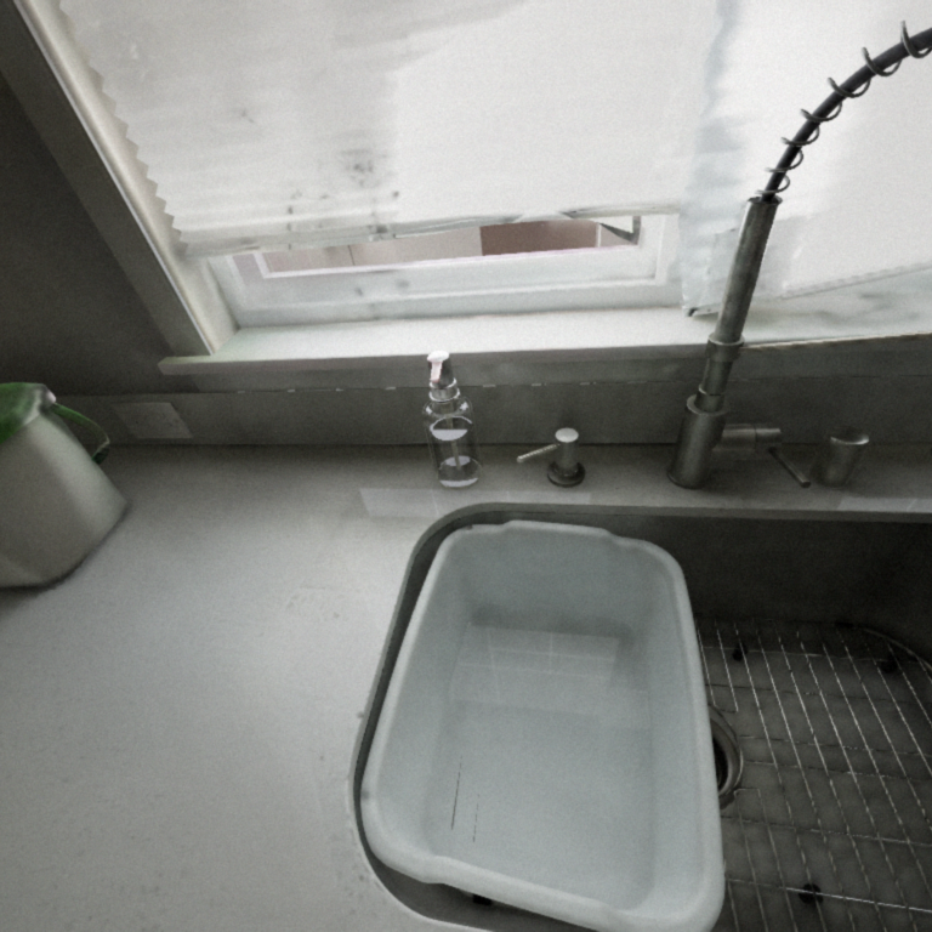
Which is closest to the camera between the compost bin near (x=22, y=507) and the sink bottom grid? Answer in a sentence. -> Between the compost bin near (x=22, y=507) and the sink bottom grid, the one closer to the camera is the sink bottom grid.
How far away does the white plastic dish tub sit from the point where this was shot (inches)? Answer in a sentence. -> Seen from the camera, the white plastic dish tub lies at a depth of 22.4 inches.
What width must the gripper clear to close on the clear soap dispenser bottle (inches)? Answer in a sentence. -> The width across the clear soap dispenser bottle works out to 2.7 inches.
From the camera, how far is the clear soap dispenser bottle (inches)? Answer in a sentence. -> Along the camera's viewing axis, the clear soap dispenser bottle is 22.8 inches out.
